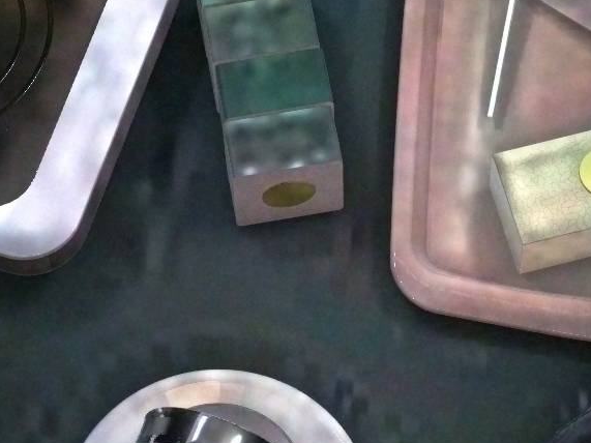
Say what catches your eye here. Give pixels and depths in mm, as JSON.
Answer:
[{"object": "dark green segmented block", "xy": [260, 30], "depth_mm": 847}]

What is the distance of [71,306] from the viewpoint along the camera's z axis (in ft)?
2.772

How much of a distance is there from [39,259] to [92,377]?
4.5 cm

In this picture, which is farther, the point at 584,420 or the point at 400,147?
the point at 400,147

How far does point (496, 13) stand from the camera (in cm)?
88.7

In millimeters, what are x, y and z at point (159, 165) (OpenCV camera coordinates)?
(-47, -19, 867)

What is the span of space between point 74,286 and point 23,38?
8.6 cm

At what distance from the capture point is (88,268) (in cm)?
85.1

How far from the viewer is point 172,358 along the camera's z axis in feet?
2.742

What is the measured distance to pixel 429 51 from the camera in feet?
2.870

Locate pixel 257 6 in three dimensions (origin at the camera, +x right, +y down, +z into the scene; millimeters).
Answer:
(-13, -73, 851)

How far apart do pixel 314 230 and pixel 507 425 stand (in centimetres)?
9.5

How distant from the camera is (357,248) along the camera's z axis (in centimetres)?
85.2

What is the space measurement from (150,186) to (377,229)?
0.079 meters

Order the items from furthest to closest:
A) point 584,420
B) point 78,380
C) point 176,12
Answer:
1. point 176,12
2. point 78,380
3. point 584,420

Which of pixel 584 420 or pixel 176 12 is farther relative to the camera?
pixel 176 12

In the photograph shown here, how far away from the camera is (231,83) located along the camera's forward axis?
83.8 centimetres

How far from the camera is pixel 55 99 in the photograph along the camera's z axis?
841mm
